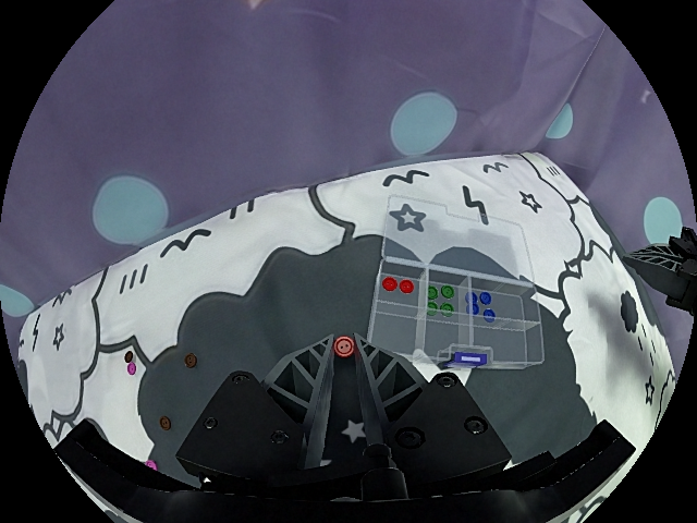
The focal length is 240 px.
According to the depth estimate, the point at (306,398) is 7.0 centimetres from the camera.
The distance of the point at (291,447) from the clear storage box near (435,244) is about 16.5 centimetres.
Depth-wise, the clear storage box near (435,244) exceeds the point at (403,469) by 14.4 centimetres.
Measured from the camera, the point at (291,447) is 3.5 centimetres away.
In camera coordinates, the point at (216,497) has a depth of 1.4 centimetres.
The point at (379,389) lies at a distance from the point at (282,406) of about 2.9 centimetres.
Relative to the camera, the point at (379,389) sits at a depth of 6.5 centimetres.
